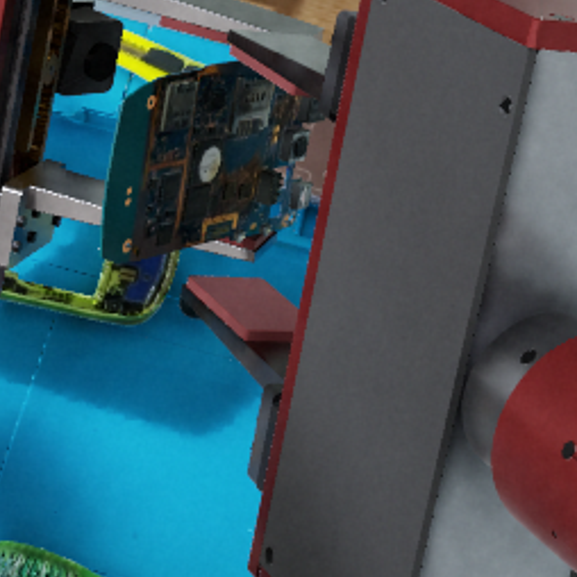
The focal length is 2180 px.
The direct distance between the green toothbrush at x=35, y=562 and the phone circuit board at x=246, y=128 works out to 190 millimetres.
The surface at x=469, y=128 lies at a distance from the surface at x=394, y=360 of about 57 millimetres.
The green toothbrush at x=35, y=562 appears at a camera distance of 721 millimetres.
